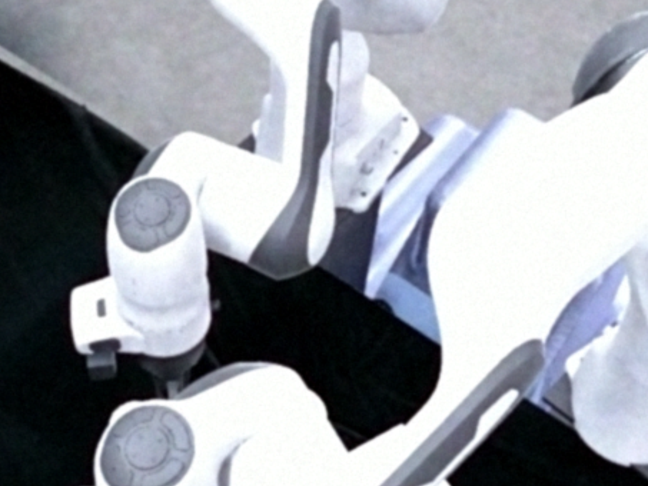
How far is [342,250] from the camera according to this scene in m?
1.92

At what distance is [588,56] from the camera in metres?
1.11

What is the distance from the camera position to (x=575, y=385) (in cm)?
167.5

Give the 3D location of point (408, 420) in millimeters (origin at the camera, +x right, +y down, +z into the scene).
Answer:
(96, 203, 1655)

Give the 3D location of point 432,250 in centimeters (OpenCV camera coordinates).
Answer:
(7.7, 0.6, 103.7)

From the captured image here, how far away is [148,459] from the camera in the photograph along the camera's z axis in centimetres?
100.3

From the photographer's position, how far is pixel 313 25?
4.087 feet

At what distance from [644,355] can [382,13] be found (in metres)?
0.44

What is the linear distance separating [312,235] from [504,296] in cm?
34.1

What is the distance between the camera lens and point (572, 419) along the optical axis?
1.66 metres

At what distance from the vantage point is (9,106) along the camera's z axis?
1.87 metres

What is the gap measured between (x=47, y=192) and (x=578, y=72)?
0.87m

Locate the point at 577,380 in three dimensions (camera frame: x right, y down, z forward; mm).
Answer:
(289, 158, 1672)

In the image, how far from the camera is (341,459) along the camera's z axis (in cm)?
105.0

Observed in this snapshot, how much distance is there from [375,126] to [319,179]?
48.9 cm

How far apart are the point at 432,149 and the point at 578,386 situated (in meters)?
0.72

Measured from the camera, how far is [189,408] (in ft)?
3.38

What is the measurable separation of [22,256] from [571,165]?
0.92 meters
